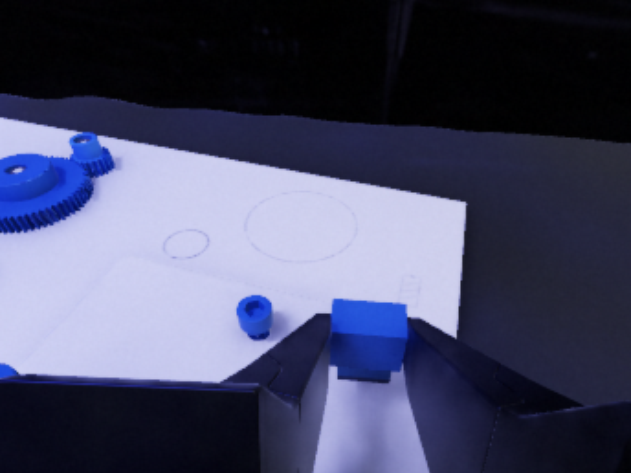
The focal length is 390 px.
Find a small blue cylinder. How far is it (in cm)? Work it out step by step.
Position in the image: (255, 312)
Opposite edges: (254, 295), (254, 341)
Span in pixels = 341 - 295 = 46 px
Real span: about 1.8 cm
Distance = focal length * real span / span in pixels = 390 * 1.8 / 46 = 15.3 cm
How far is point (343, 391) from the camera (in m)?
0.136
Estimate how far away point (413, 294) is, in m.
0.187
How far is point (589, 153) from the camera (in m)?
0.297
